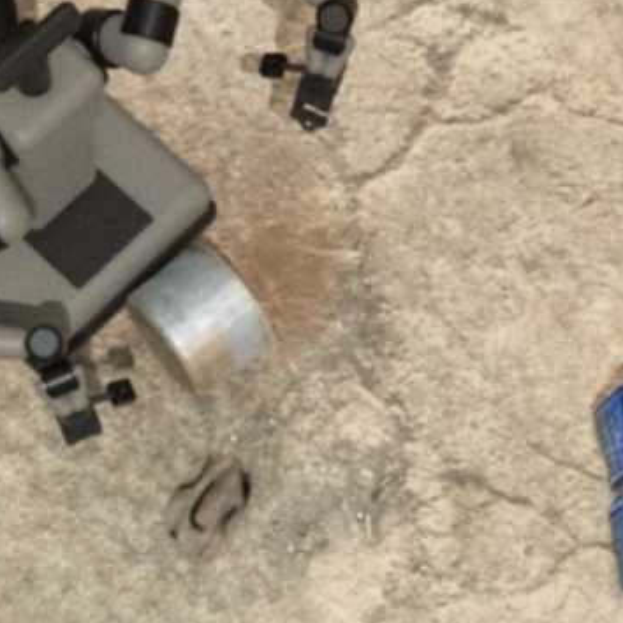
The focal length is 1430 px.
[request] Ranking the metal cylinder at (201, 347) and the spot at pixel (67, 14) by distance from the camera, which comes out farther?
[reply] The metal cylinder at (201, 347)
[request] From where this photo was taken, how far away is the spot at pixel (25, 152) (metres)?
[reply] 2.28 meters
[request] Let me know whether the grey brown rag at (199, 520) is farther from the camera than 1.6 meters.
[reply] Yes
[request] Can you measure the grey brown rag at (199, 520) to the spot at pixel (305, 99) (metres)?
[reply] 0.80 meters
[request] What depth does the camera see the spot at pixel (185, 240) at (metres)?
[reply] 2.80 meters
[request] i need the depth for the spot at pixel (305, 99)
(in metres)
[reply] 2.53 meters
